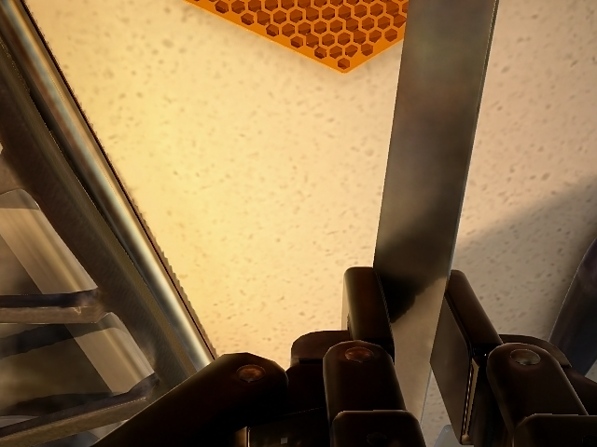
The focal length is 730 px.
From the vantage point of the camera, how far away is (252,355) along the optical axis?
124 mm

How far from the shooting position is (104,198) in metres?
0.299

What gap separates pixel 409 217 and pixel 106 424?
0.235 meters

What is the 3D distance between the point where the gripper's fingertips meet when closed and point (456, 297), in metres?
0.022

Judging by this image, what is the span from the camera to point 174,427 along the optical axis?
0.105 m

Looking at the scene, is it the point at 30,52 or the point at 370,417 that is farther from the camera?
the point at 30,52

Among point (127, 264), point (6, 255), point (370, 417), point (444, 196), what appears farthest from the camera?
point (6, 255)

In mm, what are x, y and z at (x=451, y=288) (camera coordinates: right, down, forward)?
(33, 14, 155)

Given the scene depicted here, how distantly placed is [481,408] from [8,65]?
0.193 m

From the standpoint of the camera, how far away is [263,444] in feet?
0.380

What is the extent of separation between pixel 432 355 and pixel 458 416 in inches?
1.01

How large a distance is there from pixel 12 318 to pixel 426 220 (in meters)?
0.201

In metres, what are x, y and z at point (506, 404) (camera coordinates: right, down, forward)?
(0.032, 0.028, 0.113)

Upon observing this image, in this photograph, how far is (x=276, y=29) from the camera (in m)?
0.267

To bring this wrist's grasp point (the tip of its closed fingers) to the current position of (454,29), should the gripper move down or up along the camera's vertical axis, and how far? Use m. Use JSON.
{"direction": "up", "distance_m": 0.052}

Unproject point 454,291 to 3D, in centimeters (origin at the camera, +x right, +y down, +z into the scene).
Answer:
(3.3, 1.4, 15.4)

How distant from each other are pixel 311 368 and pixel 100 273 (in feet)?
0.572

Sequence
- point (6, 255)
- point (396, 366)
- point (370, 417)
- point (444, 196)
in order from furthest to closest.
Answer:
1. point (6, 255)
2. point (396, 366)
3. point (444, 196)
4. point (370, 417)

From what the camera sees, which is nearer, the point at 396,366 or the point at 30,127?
the point at 396,366

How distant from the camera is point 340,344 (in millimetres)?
128

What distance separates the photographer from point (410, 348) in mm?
170

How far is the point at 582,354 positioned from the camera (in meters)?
0.387

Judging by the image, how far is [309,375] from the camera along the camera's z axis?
0.128 metres

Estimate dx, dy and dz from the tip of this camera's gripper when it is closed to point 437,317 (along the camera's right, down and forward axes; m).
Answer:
(0.006, 0.000, -0.012)

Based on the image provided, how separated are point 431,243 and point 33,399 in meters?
0.344

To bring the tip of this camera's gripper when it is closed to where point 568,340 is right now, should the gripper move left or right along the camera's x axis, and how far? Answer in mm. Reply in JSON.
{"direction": "right", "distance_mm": 116}

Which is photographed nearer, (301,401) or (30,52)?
(301,401)
